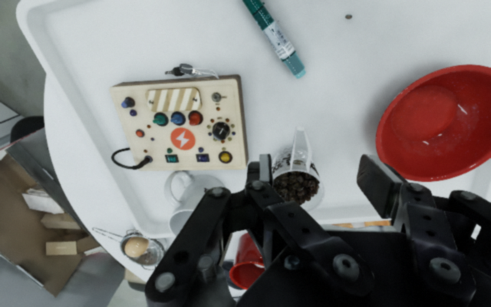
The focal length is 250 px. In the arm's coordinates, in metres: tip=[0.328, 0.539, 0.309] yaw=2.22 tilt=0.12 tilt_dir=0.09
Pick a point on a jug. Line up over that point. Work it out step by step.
Jug: at (296, 151)
Where the gripper would land: (292, 77)
Gap right in the image: about 0.009 m
Gap up in the image: about -0.087 m
Image right, in the arm's axes = (cos(yaw), sin(yaw)) = (cos(2.22), sin(2.22)) = (-0.605, 0.797)
Image up, in the arm's axes = (-sin(yaw), cos(yaw)) = (-0.797, -0.605)
Move = gap right * image right + gap up * image up = 0.009 * (-0.605, 0.797) + (-0.087) * (-0.797, -0.605) = (0.064, 0.060) m
New position = tip + move = (0.328, 0.539) + (0.064, 0.060) = (0.392, 0.599) m
Length of the move = sqrt(0.064^2 + 0.060^2) = 0.088 m
Already lined up (within 0.02 m)? 0.088 >= 0.02, so no
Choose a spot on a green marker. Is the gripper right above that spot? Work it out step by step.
Green marker: at (275, 34)
Where the gripper would land: (292, 77)
Gap right in the image: about -0.028 m
Gap up in the image: about 0.059 m
Image right, in the arm's axes = (cos(yaw), sin(yaw)) = (cos(2.22), sin(2.22)) = (-0.605, 0.797)
Image up, in the arm's axes = (-sin(yaw), cos(yaw)) = (-0.797, -0.605)
Move = gap right * image right + gap up * image up = -0.028 * (-0.605, 0.797) + 0.059 * (-0.797, -0.605) = (-0.030, -0.058) m
New position = tip + move = (0.328, 0.539) + (-0.030, -0.058) = (0.298, 0.481) m
Length of the move = sqrt((-0.030)^2 + (-0.058)^2) = 0.065 m
Lined up (within 0.02 m)? 0.065 >= 0.02, so no
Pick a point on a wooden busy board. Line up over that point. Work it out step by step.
Wooden busy board: at (213, 122)
Where the gripper would land: (292, 77)
Gap right in the image: about -0.116 m
Gap up in the image: about -0.062 m
Image right, in the arm's axes = (cos(yaw), sin(yaw)) = (cos(2.22), sin(2.22)) = (-0.605, 0.797)
Image up, in the arm's axes = (-sin(yaw), cos(yaw)) = (-0.797, -0.605)
Move = gap right * image right + gap up * image up = -0.116 * (-0.605, 0.797) + (-0.062) * (-0.797, -0.605) = (0.120, -0.055) m
New position = tip + move = (0.328, 0.539) + (0.120, -0.055) = (0.448, 0.484) m
Length of the move = sqrt(0.120^2 + (-0.055)^2) = 0.132 m
Already lined up (within 0.02 m)? 0.132 >= 0.02, so no
